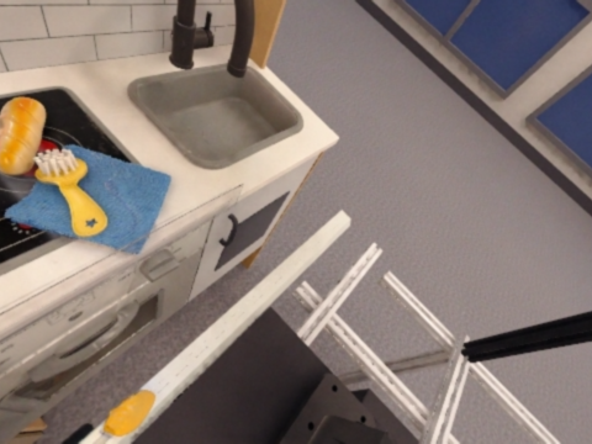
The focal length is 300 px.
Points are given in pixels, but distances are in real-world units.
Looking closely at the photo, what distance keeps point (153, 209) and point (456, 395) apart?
436 millimetres

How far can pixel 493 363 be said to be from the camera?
1241 millimetres

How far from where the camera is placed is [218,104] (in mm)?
579

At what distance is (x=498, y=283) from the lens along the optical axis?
1540mm

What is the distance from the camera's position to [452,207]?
5.710 feet

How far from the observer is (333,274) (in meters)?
1.173

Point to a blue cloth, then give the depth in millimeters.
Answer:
(125, 209), 329 millimeters

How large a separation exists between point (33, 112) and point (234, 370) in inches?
13.21

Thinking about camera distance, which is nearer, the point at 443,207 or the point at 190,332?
the point at 190,332

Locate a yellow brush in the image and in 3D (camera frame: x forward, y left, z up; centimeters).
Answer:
[67,172], at (31.2, 22.4, 5.0)

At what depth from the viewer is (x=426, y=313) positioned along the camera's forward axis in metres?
0.447

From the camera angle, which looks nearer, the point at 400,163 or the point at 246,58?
the point at 246,58

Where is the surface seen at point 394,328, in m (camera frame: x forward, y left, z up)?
(1.146, -0.396, -0.423)

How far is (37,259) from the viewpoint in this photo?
11.31 inches

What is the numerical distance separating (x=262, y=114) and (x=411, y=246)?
3.626 ft

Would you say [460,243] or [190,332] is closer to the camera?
[190,332]

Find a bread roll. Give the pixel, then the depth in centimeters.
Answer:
(21, 151), 30.4 centimeters

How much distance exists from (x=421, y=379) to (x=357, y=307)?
35.0 cm

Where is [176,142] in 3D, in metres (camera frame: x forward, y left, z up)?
(0.407, 0.155, 0.106)

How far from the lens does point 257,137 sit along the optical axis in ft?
1.876
